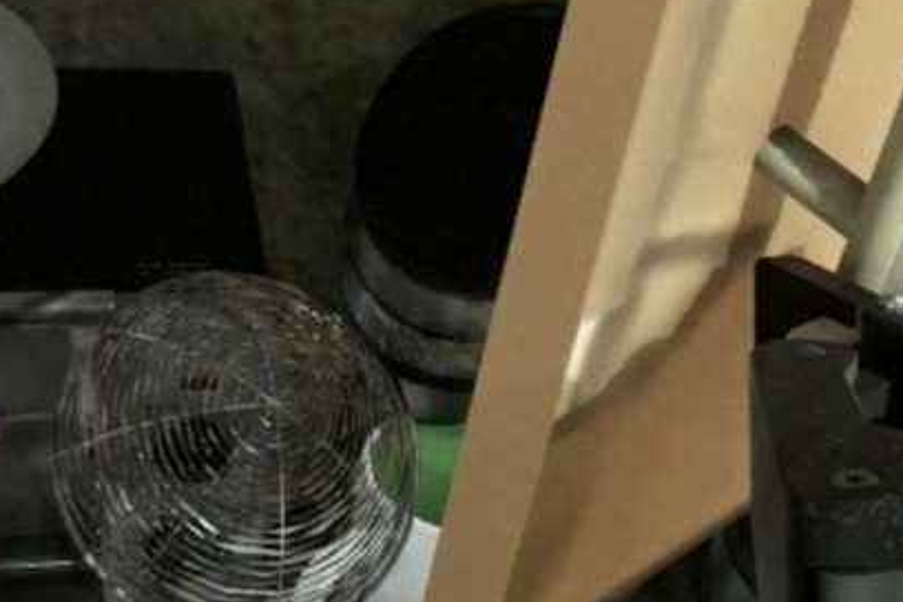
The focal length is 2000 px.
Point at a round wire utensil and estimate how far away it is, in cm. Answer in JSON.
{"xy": [403, 430], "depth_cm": 83.7}
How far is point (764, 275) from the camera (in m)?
0.322
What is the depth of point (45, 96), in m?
1.023
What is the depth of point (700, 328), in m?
0.343
